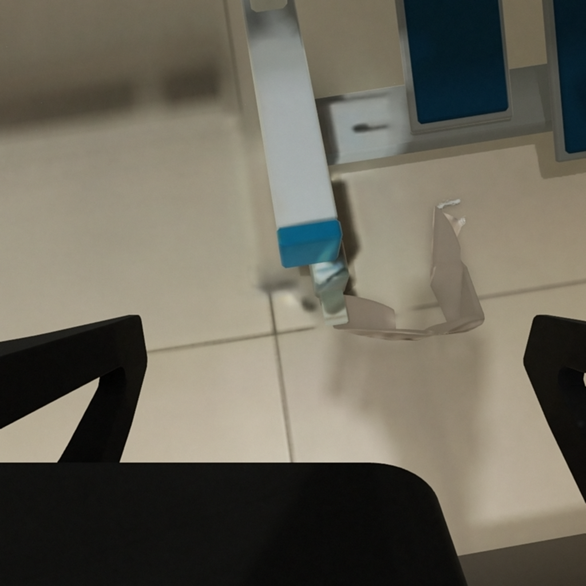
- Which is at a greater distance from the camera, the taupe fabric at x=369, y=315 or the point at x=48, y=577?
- the taupe fabric at x=369, y=315
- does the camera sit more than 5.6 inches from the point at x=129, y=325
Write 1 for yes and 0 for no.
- 0
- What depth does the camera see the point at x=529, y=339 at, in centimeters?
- about 11.4 centimeters
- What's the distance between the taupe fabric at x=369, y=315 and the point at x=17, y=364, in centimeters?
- about 46.0 centimeters
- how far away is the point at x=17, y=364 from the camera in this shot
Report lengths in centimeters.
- about 6.5 centimeters
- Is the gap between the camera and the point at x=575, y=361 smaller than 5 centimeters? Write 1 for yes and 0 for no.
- 0
